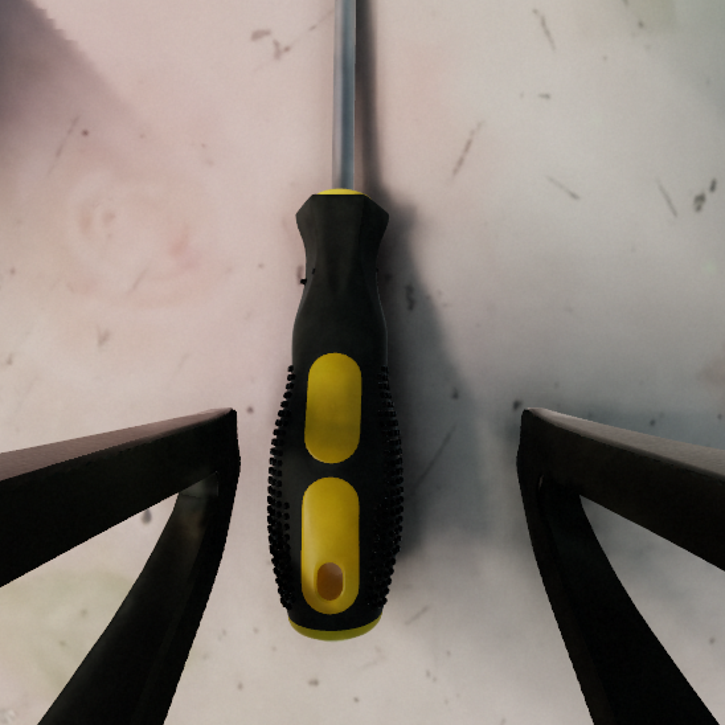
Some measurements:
For this image, determine the depth of the spot at (209, 307).
(A) 60 mm
(B) 21 mm
(C) 100 mm
(D) 36 mm
C
need distance the spot at (262, 214) to the spot at (647, 150)
(A) 46 mm
(B) 93 mm
B
dist the spot at (282, 226) to the spot at (209, 307)? Answer in mm.
26 mm.
What's the distance to the spot at (262, 214) from the camera position?
(A) 101 mm
(B) 203 mm
(C) 820 mm
(D) 408 mm
A
How far does the spot at (82, 170) lie from the point of view of this shot?
(A) 51 mm
(B) 103 mm
B
